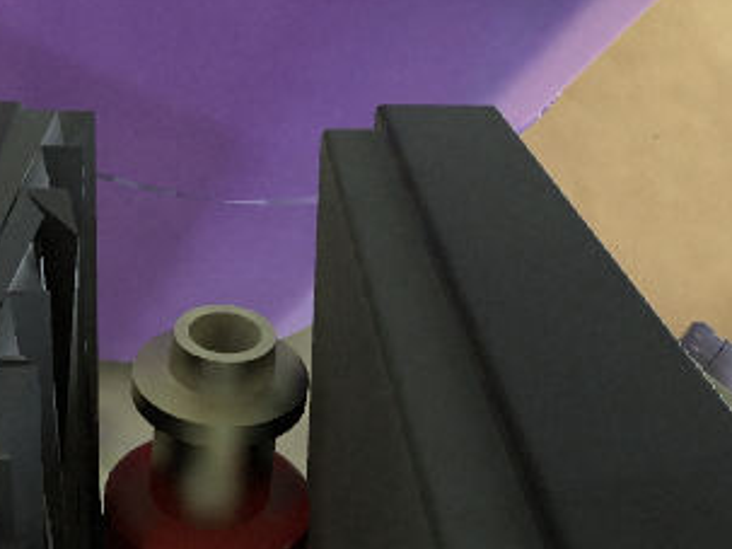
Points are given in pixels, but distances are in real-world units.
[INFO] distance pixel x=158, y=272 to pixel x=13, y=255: 15.0 cm
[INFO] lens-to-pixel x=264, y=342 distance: 7.6 cm
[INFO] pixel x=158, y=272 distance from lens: 20.5 cm
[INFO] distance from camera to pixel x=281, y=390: 7.6 cm
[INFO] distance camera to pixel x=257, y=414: 7.4 cm
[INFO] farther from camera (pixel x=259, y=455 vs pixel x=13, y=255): pixel x=259, y=455
